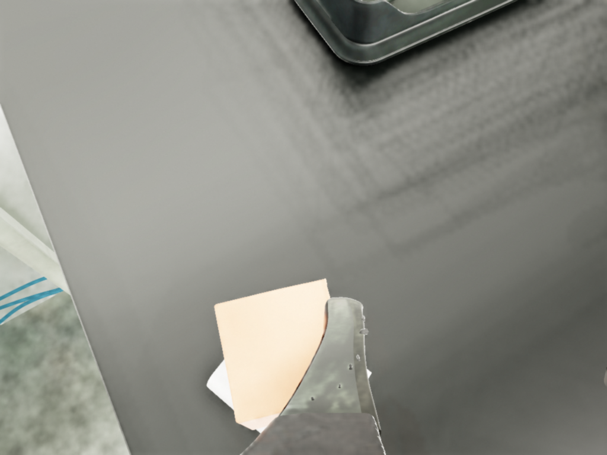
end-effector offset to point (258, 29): Left by 6 cm, up by 5 cm, forward by 24 cm.
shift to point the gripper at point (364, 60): Left by 0 cm, up by 4 cm.
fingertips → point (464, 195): 16 cm.
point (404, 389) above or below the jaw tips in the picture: Below.
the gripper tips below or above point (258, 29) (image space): Below.
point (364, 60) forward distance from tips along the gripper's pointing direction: 21 cm.
